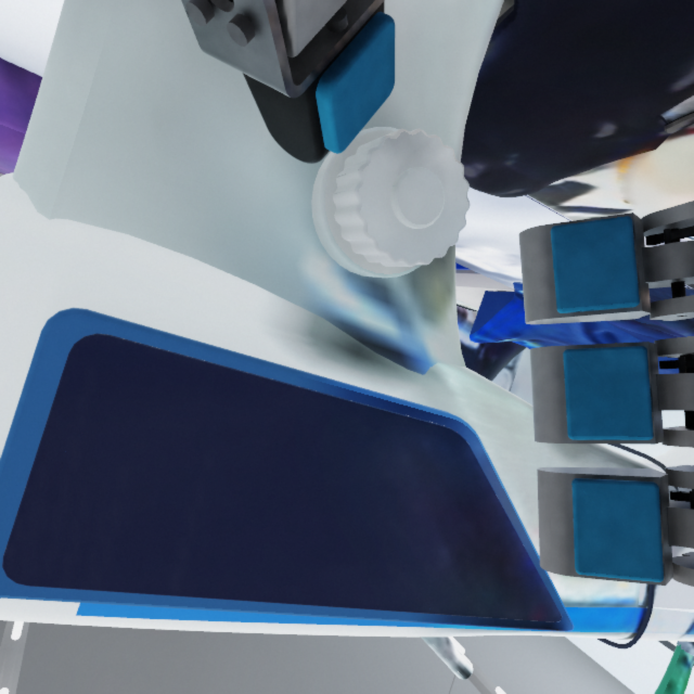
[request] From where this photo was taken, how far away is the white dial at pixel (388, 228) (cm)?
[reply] Roughly 12.5 cm.
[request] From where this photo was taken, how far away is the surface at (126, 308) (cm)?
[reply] Roughly 12.2 cm.
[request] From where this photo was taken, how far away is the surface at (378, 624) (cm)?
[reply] Roughly 17.0 cm.
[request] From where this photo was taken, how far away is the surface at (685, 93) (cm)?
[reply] Roughly 19.0 cm.
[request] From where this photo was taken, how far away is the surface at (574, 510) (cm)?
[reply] Roughly 12.7 cm.
